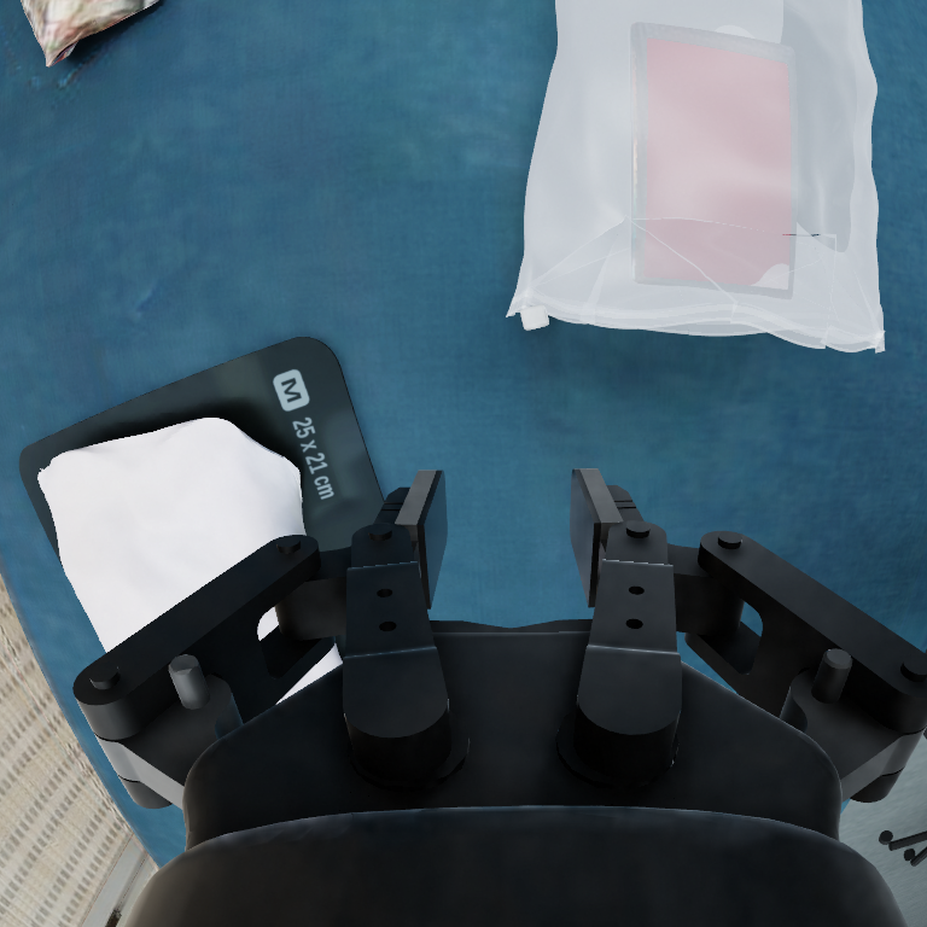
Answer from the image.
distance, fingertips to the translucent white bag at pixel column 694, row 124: 16.5 centimeters
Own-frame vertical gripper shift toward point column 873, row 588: Down
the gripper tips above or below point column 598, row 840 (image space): Above
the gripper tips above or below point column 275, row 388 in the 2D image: Below
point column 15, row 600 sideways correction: 38.5 centimeters to the left
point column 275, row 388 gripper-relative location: 11.5 centimeters to the left, 0.8 centimeters up, 12.5 centimeters forward
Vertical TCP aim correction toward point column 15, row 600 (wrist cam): Down
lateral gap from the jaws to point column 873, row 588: 23.7 centimeters to the right
